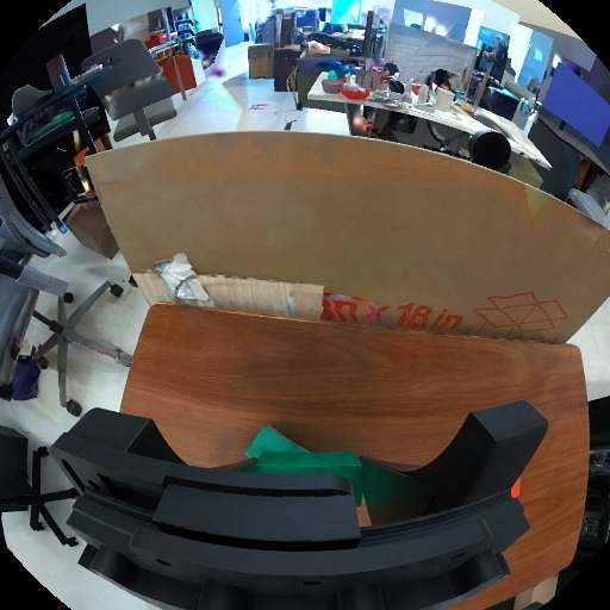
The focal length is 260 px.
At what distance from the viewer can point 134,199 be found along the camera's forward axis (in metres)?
0.187

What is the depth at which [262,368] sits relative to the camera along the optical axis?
9.28 inches

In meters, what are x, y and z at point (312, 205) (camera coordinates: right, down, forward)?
(0.006, -0.072, 0.183)

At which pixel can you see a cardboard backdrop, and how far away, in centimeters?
[354, 226], 19.2 centimeters

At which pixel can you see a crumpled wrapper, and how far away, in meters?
(176, 273), 0.248 meters

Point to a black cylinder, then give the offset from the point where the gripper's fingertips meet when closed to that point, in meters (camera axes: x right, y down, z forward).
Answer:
(483,147), offset (0.674, -0.692, 0.579)

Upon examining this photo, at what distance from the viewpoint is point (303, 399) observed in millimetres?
223

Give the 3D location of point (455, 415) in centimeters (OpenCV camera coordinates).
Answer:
(14.6, 10.7, 21.3)

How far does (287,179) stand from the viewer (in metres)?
0.169

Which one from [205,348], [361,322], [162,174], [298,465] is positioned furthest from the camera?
[361,322]

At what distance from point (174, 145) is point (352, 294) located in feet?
0.659

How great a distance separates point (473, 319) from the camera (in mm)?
255

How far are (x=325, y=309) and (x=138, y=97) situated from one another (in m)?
1.690

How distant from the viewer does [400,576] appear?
0.021 meters

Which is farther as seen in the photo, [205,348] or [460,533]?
[205,348]

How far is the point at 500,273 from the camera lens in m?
0.200

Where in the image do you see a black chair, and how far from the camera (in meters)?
(74, 495), 0.623 meters

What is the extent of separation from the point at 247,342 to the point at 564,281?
1.134ft

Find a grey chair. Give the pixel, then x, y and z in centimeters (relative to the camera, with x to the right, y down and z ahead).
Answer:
[25,279], at (-82.0, -7.5, 46.1)

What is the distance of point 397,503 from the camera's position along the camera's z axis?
0.074m

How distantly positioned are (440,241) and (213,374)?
230 millimetres

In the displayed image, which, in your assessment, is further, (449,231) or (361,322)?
(361,322)
